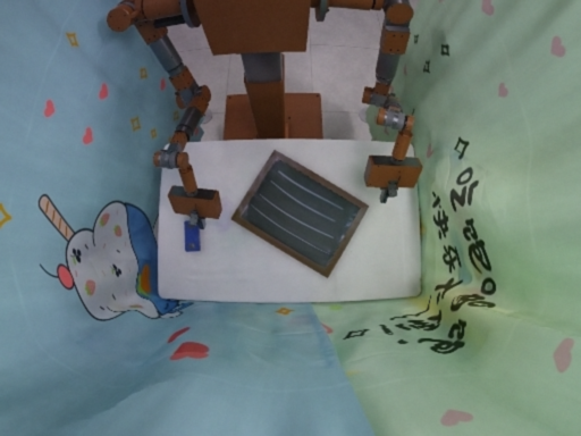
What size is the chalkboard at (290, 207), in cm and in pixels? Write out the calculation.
Actual span ≈ 40.4 cm
Edge pixels: (252, 184), (349, 242)
Span in pixels = √((349 - 252)² + (242 - 184)²) = 113 px
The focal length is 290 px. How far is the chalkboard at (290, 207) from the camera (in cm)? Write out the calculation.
Distance from the camera = focal length × actual span / span in pixels = 290 × 40.4 / 113 = 103.7 cm
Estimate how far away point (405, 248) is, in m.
1.018
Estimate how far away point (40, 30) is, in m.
0.352
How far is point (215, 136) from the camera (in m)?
1.830
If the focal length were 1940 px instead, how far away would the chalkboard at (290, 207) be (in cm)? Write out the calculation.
Distance from the camera = focal length × actual span / span in pixels = 1940 × 40.4 / 113 = 693.6 cm
